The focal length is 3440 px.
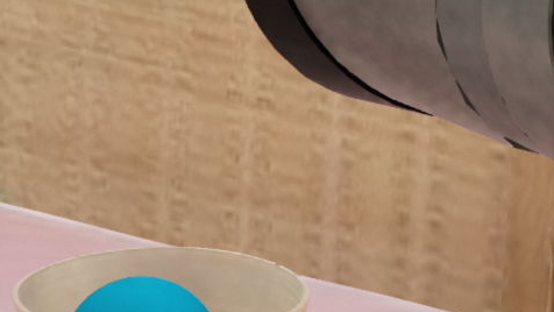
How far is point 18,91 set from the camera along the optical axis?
80.60 inches

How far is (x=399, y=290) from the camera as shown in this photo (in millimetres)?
1879

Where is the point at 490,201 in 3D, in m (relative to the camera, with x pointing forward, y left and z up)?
(1.830, -0.114, -0.024)

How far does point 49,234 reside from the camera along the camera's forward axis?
5.290ft

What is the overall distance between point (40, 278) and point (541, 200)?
0.496 meters

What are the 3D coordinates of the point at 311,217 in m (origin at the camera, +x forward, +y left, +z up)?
(1.912, -0.019, -0.034)

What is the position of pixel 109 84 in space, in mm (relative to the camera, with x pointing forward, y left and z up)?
(1997, 97, 42)

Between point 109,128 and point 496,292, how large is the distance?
0.285 m

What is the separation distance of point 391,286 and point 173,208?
16.1cm

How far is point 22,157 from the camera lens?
205.4 cm

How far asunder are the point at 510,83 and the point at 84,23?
4.085 ft

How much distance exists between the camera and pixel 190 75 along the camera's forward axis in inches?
77.00

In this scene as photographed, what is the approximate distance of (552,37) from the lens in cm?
75.1

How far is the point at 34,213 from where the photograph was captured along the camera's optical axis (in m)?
1.650

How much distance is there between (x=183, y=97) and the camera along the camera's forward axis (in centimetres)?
196.2

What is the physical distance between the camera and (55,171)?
2037mm
